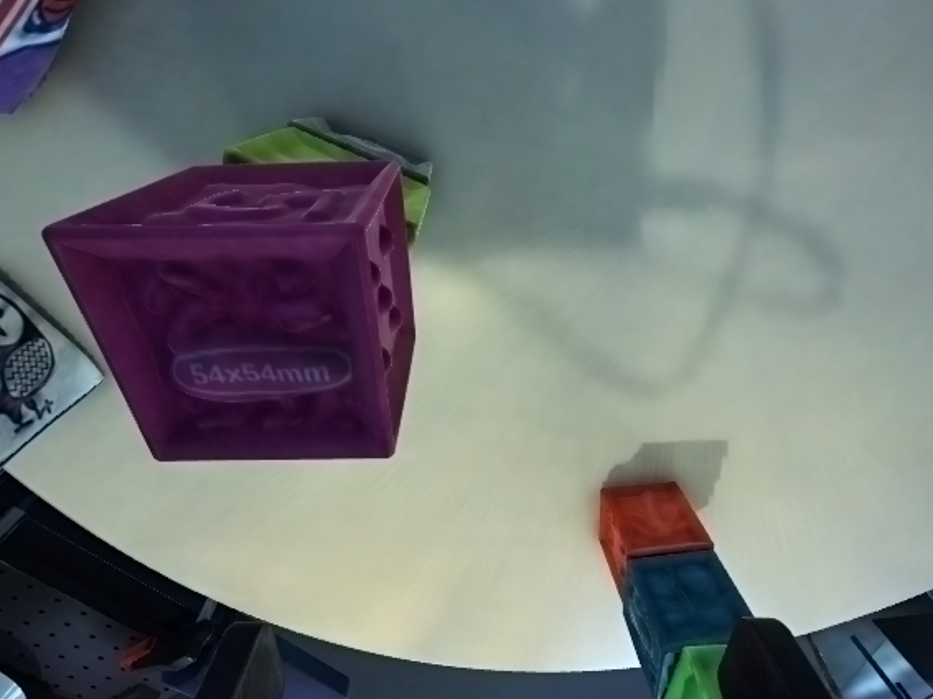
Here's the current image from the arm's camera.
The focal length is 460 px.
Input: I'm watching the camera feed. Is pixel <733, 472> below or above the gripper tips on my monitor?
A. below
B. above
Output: B.
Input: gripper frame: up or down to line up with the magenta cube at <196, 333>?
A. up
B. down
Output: A.
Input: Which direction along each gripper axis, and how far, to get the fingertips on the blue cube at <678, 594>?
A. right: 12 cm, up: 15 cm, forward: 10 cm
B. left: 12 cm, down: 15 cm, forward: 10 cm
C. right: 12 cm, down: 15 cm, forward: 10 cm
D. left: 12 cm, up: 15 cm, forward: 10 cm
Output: C.
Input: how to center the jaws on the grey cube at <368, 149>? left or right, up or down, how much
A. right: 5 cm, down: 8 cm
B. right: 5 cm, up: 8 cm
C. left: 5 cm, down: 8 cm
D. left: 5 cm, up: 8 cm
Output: D.
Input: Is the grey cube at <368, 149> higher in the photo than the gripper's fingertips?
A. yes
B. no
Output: A.
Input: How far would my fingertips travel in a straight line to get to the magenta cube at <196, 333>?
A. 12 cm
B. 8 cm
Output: B.
